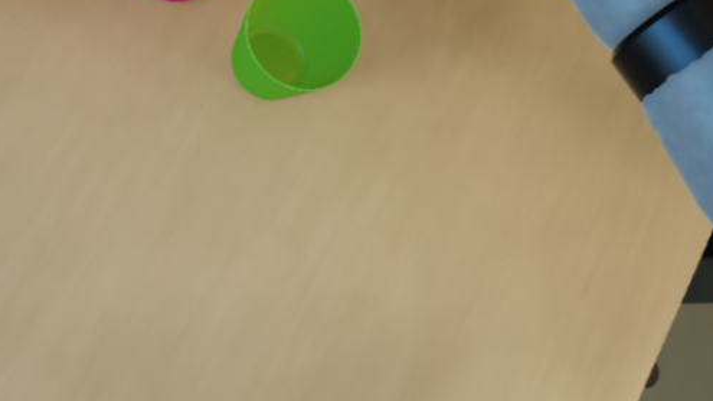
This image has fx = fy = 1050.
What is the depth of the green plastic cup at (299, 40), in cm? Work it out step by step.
Real span: about 8.0 cm
Edge pixels: (243, 19), (355, 61)
Apparent span = sqrt((355 - 243)^2 + (61 - 19)^2) = 120 px
Depth = focal length * real span / apparent span = 1050 * 8.0 / 120 = 70.0 cm
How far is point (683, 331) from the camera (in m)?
1.619
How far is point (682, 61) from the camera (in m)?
0.382
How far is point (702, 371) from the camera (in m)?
1.616
